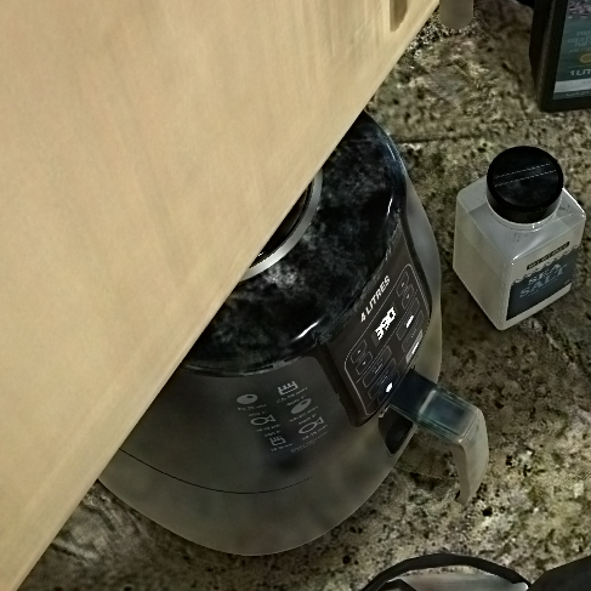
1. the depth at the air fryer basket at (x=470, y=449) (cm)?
94.3
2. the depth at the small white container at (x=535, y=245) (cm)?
102.1
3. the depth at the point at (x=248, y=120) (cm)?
44.9
